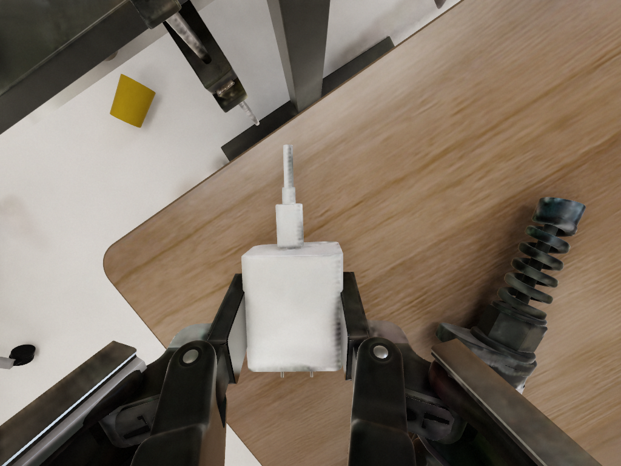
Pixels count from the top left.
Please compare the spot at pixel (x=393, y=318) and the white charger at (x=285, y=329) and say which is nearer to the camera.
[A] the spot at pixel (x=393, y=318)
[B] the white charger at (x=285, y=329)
[B] the white charger at (x=285, y=329)
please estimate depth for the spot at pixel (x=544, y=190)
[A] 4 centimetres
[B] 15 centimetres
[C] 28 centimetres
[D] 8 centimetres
[B] 15 centimetres
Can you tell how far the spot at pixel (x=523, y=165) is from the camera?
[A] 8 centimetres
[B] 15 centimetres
[B] 15 centimetres
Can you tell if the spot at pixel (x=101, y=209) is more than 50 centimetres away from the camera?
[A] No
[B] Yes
[B] Yes
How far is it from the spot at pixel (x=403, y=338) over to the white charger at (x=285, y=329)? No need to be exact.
4 centimetres
